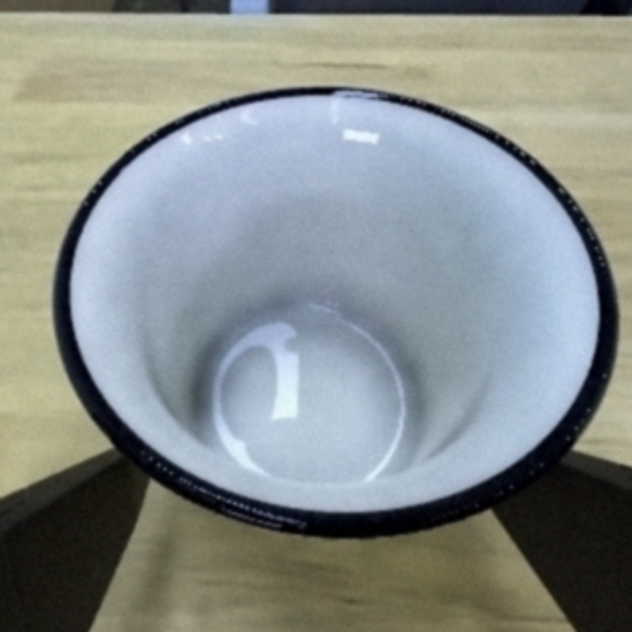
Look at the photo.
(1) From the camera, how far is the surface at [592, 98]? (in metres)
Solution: 0.272
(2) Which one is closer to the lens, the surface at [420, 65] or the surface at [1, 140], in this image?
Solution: surface at [1, 140]
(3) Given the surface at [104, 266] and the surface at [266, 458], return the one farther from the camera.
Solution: surface at [266, 458]
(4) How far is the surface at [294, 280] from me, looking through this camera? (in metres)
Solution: 0.144
